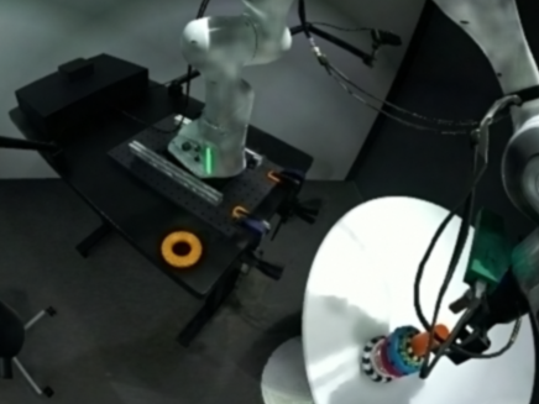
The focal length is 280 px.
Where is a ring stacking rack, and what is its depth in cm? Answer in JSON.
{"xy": [367, 370], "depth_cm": 42.7}
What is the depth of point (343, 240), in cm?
67.2
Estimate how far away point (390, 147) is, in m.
2.008
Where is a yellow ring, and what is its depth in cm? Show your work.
Pixel: (166, 252)
Edges: (162, 248), (201, 248)
Span in the image = 201 − 162 = 39 px
Actual span ≈ 8.6 cm
Distance = focal length × actual span / span in the image = 280 × 8.6 / 39 = 61.7 cm
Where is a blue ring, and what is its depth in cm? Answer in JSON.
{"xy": [392, 350], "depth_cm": 38.0}
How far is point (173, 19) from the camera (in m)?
1.323
